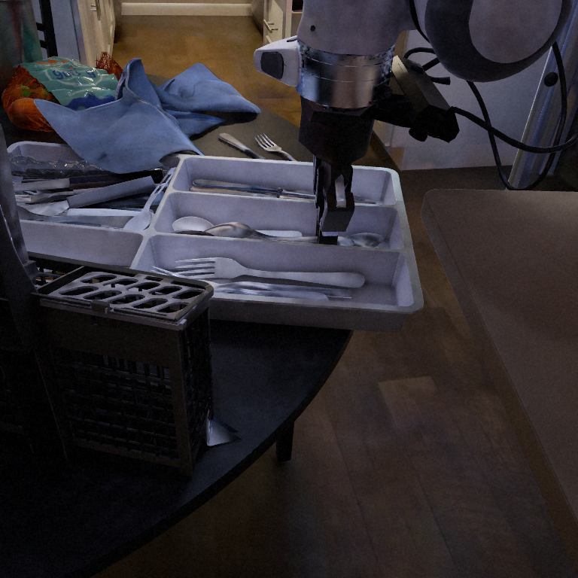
(1) Can you tell how far the grey dishwasher cutlery basket at 68,369 is from the camera? Use a full sentence.
Solution: The distance between the camera and the grey dishwasher cutlery basket at 68,369 comes out to 0.424 metres.
(2) Using depth, how far is pixel 168,327 from the grey dishwasher cutlery basket at 68,369? Use a full sentence.
Solution: Taking depth into account, pixel 168,327 and the grey dishwasher cutlery basket at 68,369 are 0.127 metres apart.
(3) how far away is pixel 522,378 from the camera in this shot
Use a full sentence.
Solution: From the lens, pixel 522,378 is about 0.327 metres away.
(4) Looking at this photo, what's the depth of the metal cutlery at 323,290? Use a full sentence.
Solution: The metal cutlery at 323,290 appears at a camera distance of 0.607 metres.
(5) Give the depth of pixel 319,274 relative to the camera. Use a full sentence.
Solution: The depth at pixel 319,274 is 0.608 metres.
(6) Pixel 202,567 or pixel 45,194: which one is nearer the camera? Use a full sentence.
Solution: Depth-wise, of pixel 202,567 and pixel 45,194, the nearer is pixel 45,194.
(7) camera-to-pixel 441,403 minus camera-to-light blue towel at 160,125? Use a full sentence.
Solution: The additional distance from the camera to pixel 441,403, beyond the light blue towel at 160,125, is 0.681 metres.
